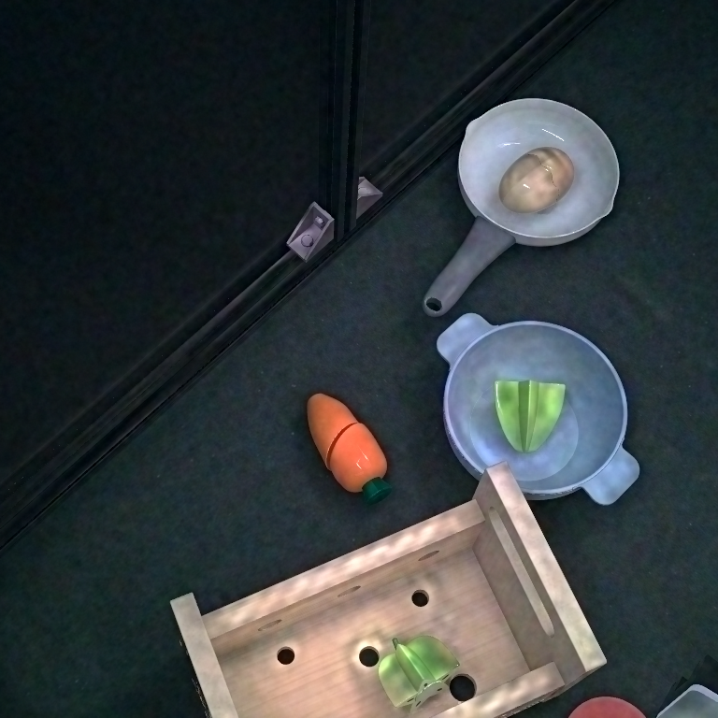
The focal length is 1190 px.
The toy half star fruit at column 531, row 414 lies at a distance from the orange carrot at column 354, row 444 of about 11.8 cm.
By my estimate, the orange carrot at column 354, row 444 is 77.3 cm from the camera.
The toy half star fruit at column 531, row 414 and the spot at pixel column 63, row 230 differ in depth, and the closer of them is the spot at pixel column 63, row 230.
